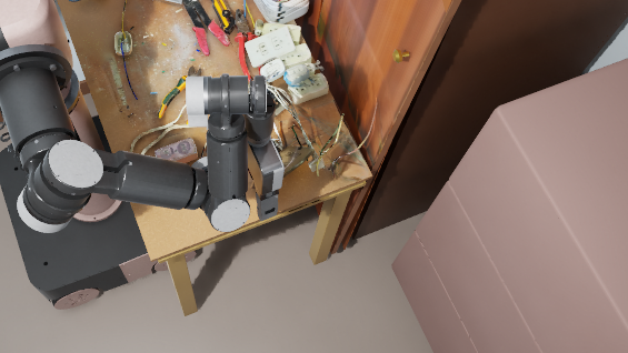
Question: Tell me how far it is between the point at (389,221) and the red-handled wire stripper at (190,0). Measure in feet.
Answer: 3.3

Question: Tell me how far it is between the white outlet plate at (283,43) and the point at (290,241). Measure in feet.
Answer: 2.8

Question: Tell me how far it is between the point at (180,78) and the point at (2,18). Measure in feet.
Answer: 2.0

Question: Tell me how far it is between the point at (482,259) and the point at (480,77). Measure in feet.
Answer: 1.4

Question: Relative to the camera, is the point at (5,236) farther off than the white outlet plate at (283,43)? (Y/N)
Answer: Y

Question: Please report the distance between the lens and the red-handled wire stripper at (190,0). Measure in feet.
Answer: 6.1

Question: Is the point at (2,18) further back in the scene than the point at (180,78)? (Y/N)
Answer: N

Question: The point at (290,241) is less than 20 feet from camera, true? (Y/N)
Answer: Y

